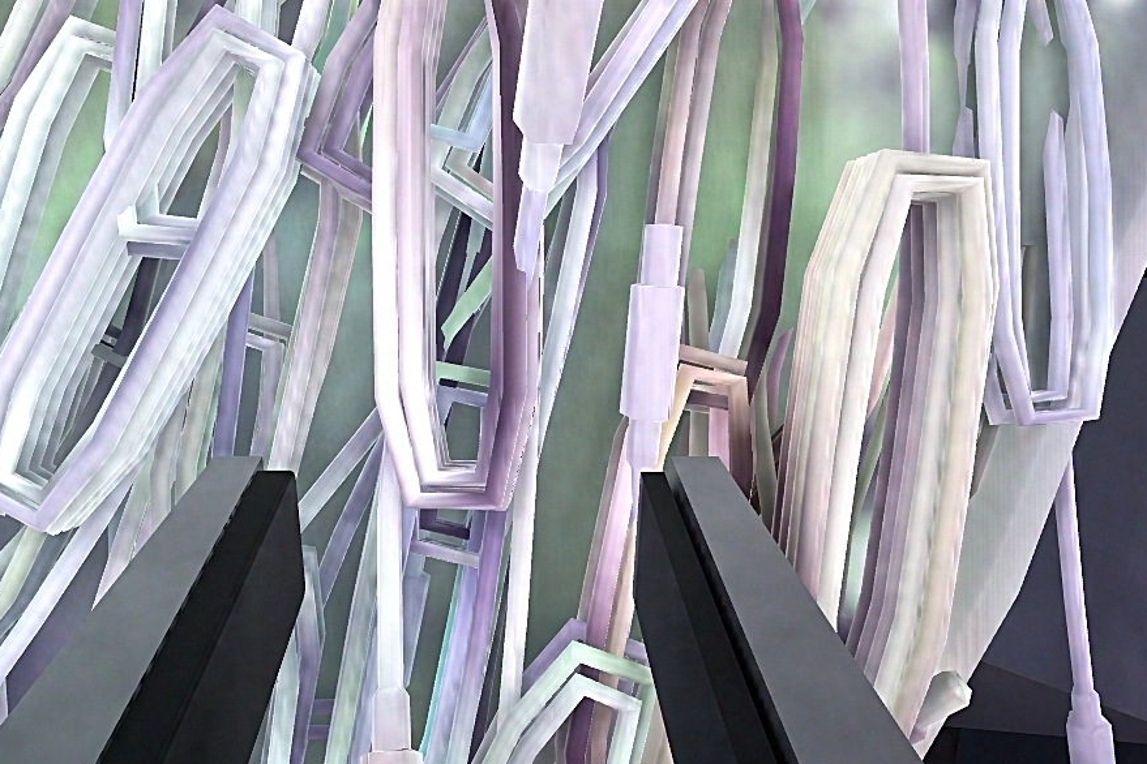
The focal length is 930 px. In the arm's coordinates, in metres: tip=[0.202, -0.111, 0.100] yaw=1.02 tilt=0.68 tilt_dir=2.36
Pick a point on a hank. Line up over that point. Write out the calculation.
Hank: at (60, 314)
Spot straight below the gripper: (404, 588)
Error right in the image ~ -0.047 m
Error up in the image ~ 0.033 m
Image right, in the arm's axes = (cos(yaw), sin(yaw)) = (cos(1.02), sin(1.02)) = (0.523, 0.852)
Image up, in the arm's axes = (-sin(yaw), cos(yaw)) = (-0.852, 0.523)
Move = error right * image right + error up * image up = -0.047 * (0.523, 0.852) + 0.033 * (-0.852, 0.523) = (-0.053, -0.023) m
Target = tip + move = (0.202, -0.111) + (-0.053, -0.023) = (0.149, -0.134) m
Distance to move = sqrt((-0.053)**2 + (-0.023)**2) = 0.058 m
Lined up before the move (within 0.02 m)? 0.058 >= 0.02, so no
